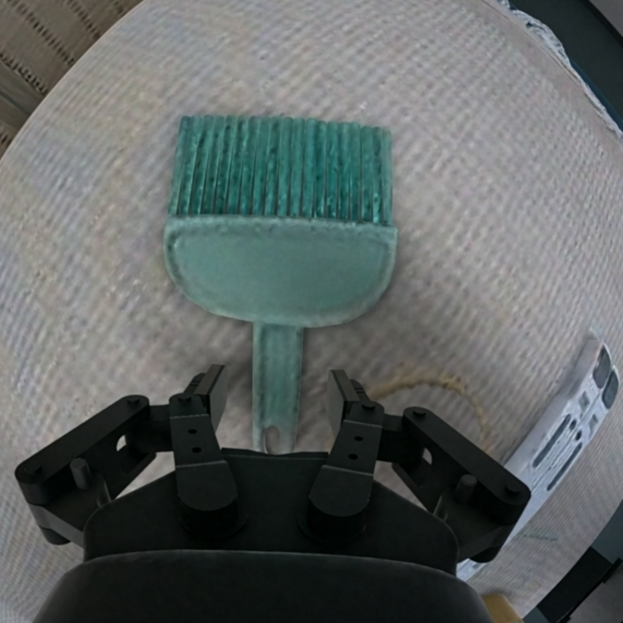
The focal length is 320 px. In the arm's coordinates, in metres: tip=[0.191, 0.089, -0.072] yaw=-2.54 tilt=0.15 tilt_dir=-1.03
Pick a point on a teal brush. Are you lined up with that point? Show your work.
Teal brush: at (234, 263)
Going straight down, the gripper lands at: (277, 384)
Gap right in the image: about -0.023 m
Gap up in the image: about 0.060 m
Image right, in the arm's axes = (cos(yaw), sin(yaw)) = (cos(-2.54), sin(-2.54)) = (-0.824, -0.566)
Image up, in the arm's axes = (-sin(yaw), cos(yaw)) = (0.566, -0.824)
Move = gap right * image right + gap up * image up = -0.023 * (-0.824, -0.566) + 0.060 * (0.566, -0.824) = (0.053, -0.036) m
Goal = tip + move = (0.191, 0.089) + (0.053, -0.036) = (0.244, 0.053) m
Distance to move = sqrt(0.053^2 + (-0.036)^2) = 0.064 m
Lined up (within 0.02 m)? 0.064 >= 0.02, so no
